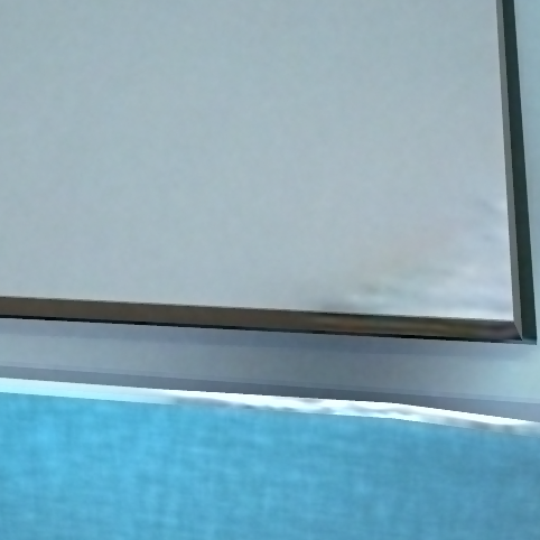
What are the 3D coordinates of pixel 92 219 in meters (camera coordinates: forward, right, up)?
(0.575, -0.055, 0.016)

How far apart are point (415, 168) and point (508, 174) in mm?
29

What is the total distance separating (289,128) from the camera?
0.60 meters

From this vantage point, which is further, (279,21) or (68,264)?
(279,21)

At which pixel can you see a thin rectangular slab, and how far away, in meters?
(341,180), 0.583 meters

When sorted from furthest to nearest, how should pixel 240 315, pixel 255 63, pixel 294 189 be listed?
pixel 255 63 > pixel 294 189 > pixel 240 315

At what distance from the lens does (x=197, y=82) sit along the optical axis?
62.7 cm

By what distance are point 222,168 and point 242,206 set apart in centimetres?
2.1

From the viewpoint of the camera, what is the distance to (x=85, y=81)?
0.63 m

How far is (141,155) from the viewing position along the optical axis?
23.55 inches

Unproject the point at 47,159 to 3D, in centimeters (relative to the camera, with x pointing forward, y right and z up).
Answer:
(59.9, -7.1, 3.5)

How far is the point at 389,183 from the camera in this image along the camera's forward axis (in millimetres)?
582

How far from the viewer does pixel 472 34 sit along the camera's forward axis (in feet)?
2.10

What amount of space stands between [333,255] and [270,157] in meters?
0.05

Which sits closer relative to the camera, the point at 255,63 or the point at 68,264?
the point at 68,264

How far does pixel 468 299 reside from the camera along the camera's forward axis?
0.54 m

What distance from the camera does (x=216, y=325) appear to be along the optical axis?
1.811 feet

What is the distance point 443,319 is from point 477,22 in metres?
0.15
